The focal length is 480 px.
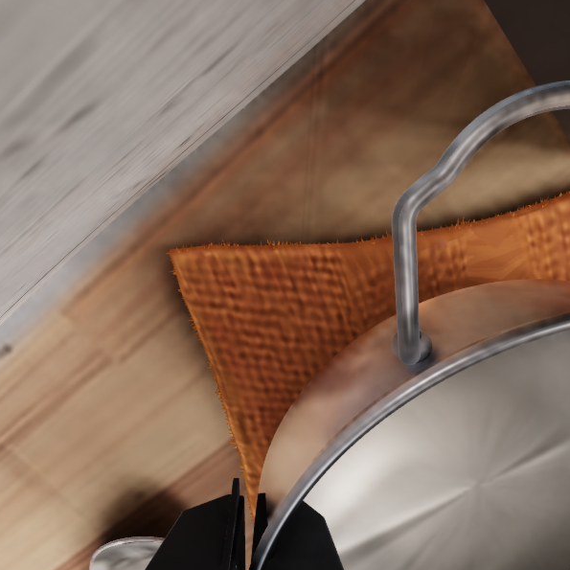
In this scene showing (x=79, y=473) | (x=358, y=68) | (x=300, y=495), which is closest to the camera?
(x=300, y=495)

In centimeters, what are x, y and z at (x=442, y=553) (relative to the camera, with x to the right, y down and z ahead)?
(3.5, 5.9, 10.3)

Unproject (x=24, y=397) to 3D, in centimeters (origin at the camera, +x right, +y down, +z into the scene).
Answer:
(-6.1, 2.6, 11.2)

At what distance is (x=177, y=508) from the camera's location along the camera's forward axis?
121 millimetres

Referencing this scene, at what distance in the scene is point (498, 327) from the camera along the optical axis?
2.51 inches

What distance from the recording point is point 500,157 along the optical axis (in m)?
0.095

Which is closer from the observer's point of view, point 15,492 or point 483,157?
point 483,157

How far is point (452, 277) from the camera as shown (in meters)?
0.095

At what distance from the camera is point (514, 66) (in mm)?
91

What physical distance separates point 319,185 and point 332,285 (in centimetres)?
2.0

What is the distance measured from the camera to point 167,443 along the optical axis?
0.115 m

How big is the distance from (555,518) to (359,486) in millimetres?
46

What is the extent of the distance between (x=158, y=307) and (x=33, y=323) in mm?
28

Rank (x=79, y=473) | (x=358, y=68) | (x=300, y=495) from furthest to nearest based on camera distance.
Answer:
(x=79, y=473)
(x=358, y=68)
(x=300, y=495)

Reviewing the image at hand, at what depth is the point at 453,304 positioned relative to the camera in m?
0.074

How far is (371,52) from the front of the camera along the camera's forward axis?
0.296 ft

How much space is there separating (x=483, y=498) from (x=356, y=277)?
54 millimetres

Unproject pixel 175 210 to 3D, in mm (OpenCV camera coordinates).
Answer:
(-22, -15, 99)

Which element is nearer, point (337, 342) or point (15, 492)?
point (337, 342)

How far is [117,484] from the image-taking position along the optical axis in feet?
0.391

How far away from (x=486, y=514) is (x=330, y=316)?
0.055 m

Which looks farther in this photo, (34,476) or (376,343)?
(34,476)

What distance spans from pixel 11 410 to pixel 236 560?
0.244ft
